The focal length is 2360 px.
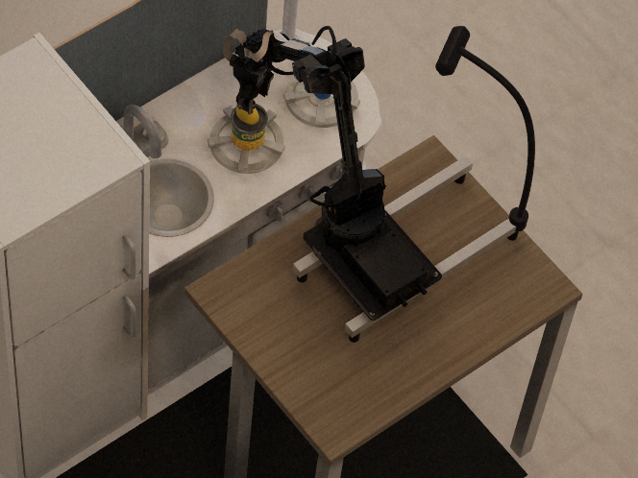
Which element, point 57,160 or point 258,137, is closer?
point 57,160

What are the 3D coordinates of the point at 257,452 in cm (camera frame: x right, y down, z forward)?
(-11.5, 39.7, 438.5)

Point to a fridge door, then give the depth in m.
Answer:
[64, 370], 4.035 m

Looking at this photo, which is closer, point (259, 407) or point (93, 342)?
point (93, 342)

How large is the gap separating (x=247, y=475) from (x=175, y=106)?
0.705 meters

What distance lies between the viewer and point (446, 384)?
3.829 metres

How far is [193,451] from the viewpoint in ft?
14.360

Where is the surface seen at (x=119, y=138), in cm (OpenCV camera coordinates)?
(-31.3, -15.8, 370.4)

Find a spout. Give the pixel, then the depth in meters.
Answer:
(130,115), 4.019 meters

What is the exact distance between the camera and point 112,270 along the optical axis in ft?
12.721

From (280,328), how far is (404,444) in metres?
0.640

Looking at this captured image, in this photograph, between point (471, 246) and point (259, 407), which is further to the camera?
point (259, 407)

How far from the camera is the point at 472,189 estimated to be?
4.034m

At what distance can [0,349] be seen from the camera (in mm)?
3871

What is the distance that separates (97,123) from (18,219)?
0.216 m

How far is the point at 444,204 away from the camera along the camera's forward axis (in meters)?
4.014

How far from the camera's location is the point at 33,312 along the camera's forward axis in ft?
12.482

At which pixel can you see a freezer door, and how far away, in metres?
(53, 258), 3.715 metres

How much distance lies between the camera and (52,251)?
145.55 inches

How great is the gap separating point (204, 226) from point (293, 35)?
42.7 cm
